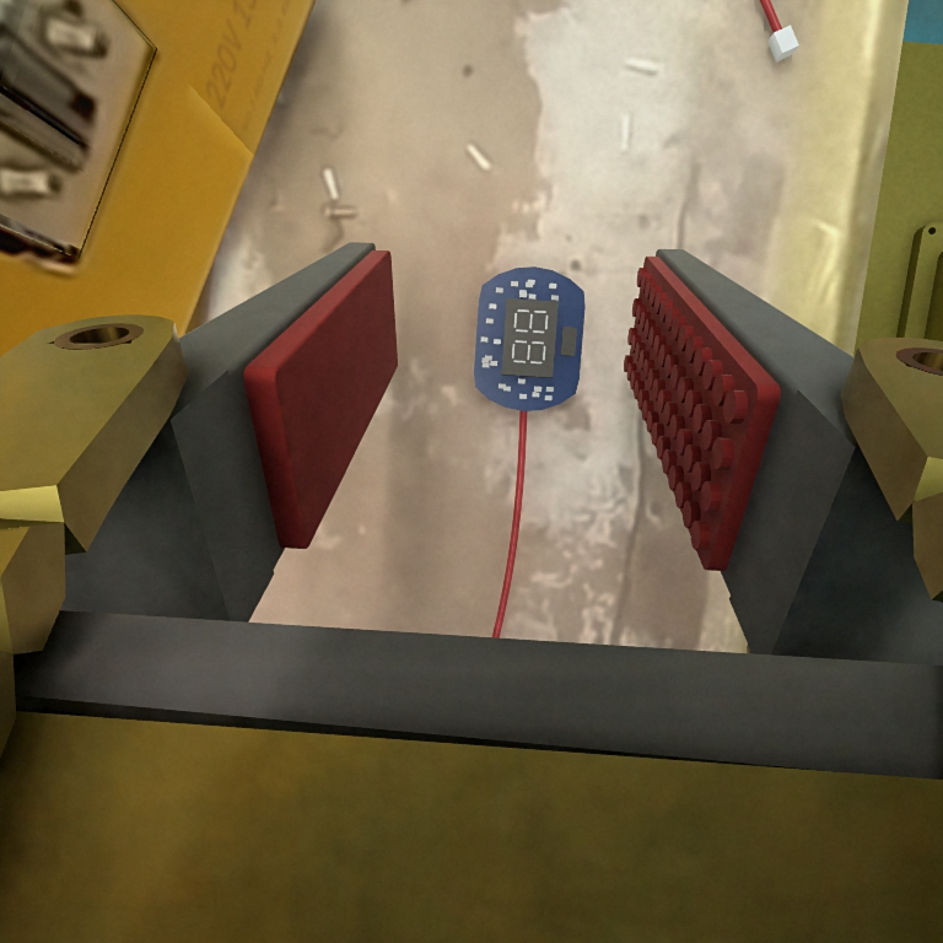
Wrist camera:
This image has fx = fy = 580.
Input: Please tell me the depth of the spot at [232, 39] as seen from the camera.
Output: 10.4 cm
Input: Which way should I jog the tool to line it up with the wire connector at pixel [785, 46], left or right?
Output: right
Input: tcp to the spot at [576, 355] along the approach axis, how far
Output: 1.7 cm
Input: In this image, is the spot at [224, 144] less than 3 cm from the tips of the fingers? (Y/N)
Output: N
Input: Would the wire connector at pixel [785, 46] remain out ahead of the end effector after it moves 7 cm forward? (Y/N)
Output: N
Input: Is it a move to the right to line the TCP up with the spot at [576, 355]? (Y/N)
Output: Y
Input: What is the Euclidean distance from the gripper fingertips to the blue circuit board at pixel [540, 349]?
Output: 2.1 cm
